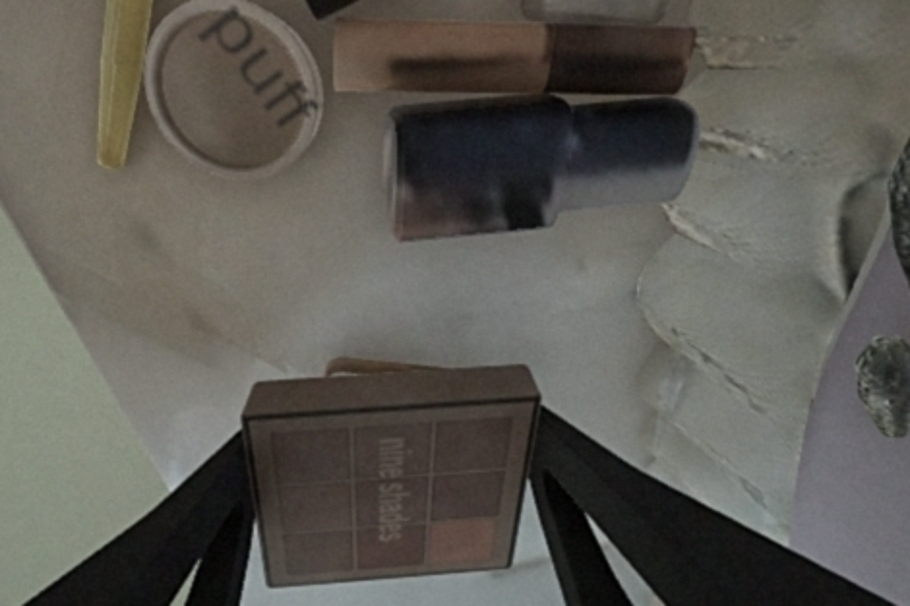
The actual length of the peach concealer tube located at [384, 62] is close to 61 millimeters.
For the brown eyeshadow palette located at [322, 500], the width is 63 millimeters.
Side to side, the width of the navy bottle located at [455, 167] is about 54 millimeters.
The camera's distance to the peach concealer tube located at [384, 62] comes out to 124 millimeters.
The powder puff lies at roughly 126 millimeters from the camera.
